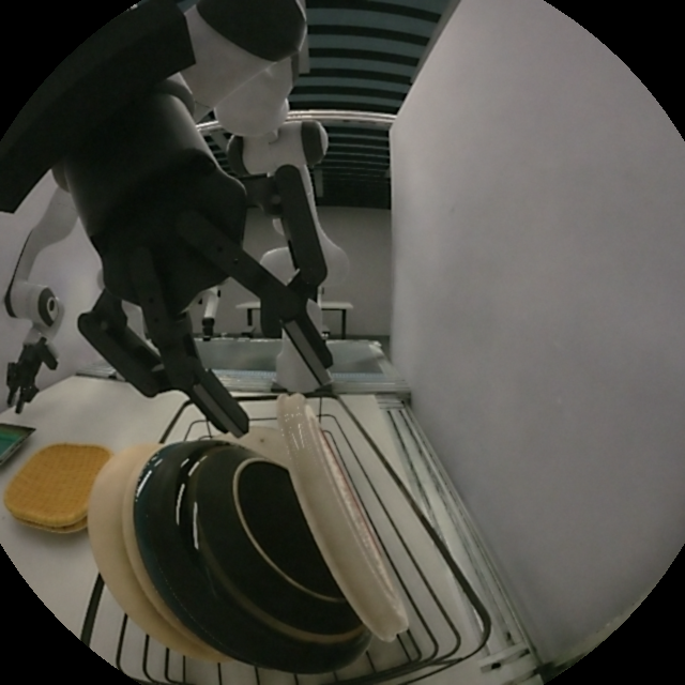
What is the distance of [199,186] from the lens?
0.319ft

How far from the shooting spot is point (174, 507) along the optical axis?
0.113 m

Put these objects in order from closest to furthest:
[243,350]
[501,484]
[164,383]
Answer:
[164,383] < [501,484] < [243,350]

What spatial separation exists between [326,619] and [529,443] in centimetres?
28.6

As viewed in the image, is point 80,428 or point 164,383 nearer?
point 164,383

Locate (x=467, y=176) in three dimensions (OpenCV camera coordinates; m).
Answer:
(0.220, -0.294, 0.386)

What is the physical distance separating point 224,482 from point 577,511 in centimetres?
31.6

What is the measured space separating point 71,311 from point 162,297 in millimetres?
1121

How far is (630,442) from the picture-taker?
121 millimetres

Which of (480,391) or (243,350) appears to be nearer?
(480,391)

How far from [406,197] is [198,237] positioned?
2.655 feet

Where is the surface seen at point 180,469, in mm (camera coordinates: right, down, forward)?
(-106, 83, 143)

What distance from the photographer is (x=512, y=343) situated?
0.313 meters

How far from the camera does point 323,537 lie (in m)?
0.094

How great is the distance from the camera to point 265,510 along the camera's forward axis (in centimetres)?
15.6

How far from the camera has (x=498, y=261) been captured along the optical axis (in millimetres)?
336

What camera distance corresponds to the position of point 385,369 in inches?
36.23
